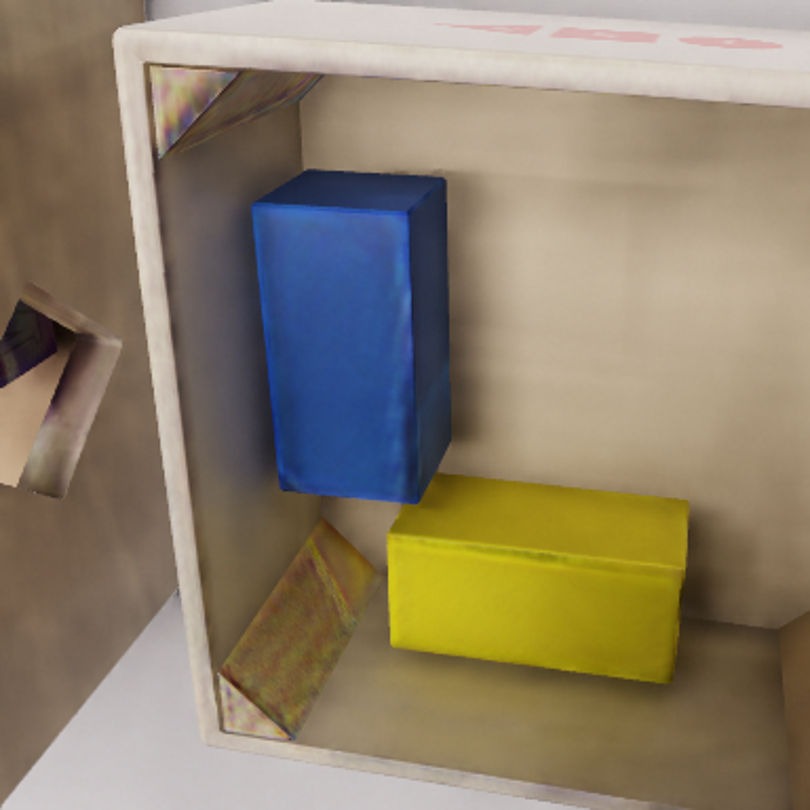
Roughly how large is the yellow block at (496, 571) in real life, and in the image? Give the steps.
Physical span ~ 5.9 cm
Edge pixels: (388, 560), (683, 592)
Apparent span = sqrt((683 - 388)**2 + (592 - 560)**2) = 297 px
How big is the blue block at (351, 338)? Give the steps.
Physical span ~ 6.3 cm
Edge pixels: (348, 170), (355, 497)
Apparent span = sqrt((355 - 348)**2 + (497 - 170)**2) = 327 px
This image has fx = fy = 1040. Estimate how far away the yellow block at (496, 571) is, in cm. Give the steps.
Distance = focal length * physical span / apparent span = 1040 * 5.9 / 297 = 20.7 cm
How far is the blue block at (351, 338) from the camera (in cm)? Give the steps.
Distance = focal length * physical span / apparent span = 1040 * 6.3 / 327 = 20.0 cm
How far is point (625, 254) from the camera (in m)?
0.20
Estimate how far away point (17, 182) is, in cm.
16.9
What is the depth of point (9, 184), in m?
0.17
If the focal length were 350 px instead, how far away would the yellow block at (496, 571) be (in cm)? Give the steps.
Distance = focal length * physical span / apparent span = 350 * 5.9 / 297 = 7.0 cm
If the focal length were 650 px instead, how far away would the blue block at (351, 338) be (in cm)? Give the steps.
Distance = focal length * physical span / apparent span = 650 * 6.3 / 327 = 12.5 cm
